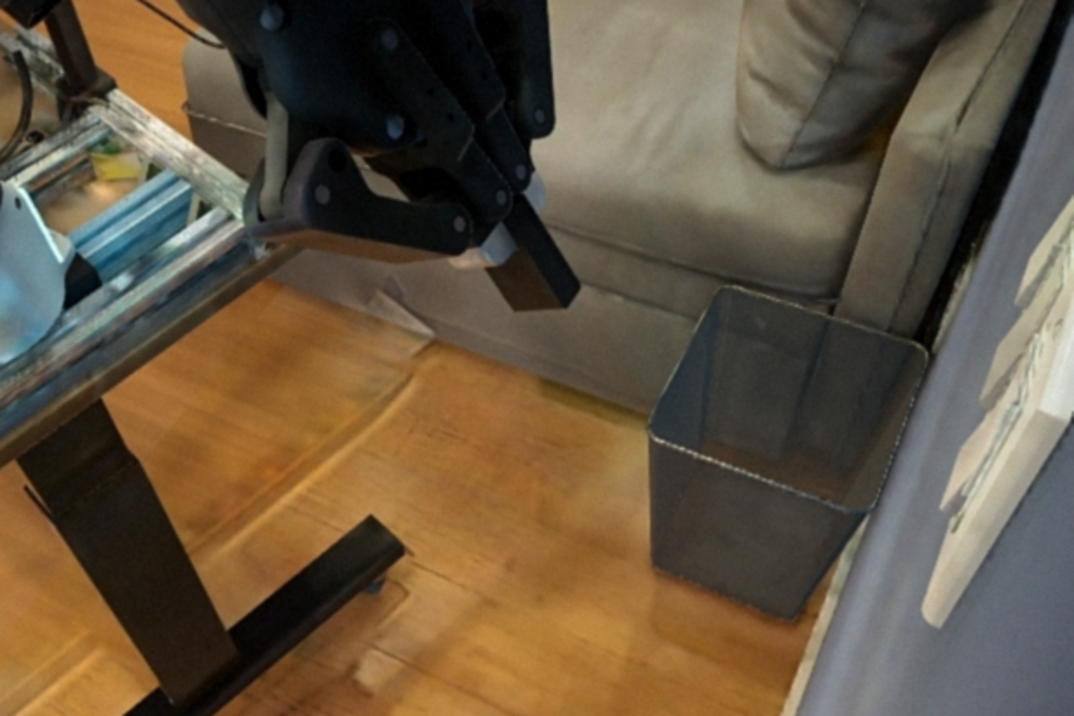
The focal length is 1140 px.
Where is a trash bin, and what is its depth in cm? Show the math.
Position in the image: (804, 474)
Edge pixels: (714, 595), (817, 311)
Size in the image = sqrt((817 - 714)^2 + (595 - 311)^2) = 302 px
Real size: about 40.3 cm
Distance from the camera = focal length * real size / size in the image = 1140 * 40.3 / 302 = 152.1 cm
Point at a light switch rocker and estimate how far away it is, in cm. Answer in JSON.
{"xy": [1008, 356], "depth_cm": 35.9}
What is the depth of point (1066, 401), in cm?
26.7
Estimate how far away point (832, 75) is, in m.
1.306
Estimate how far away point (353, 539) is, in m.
1.543
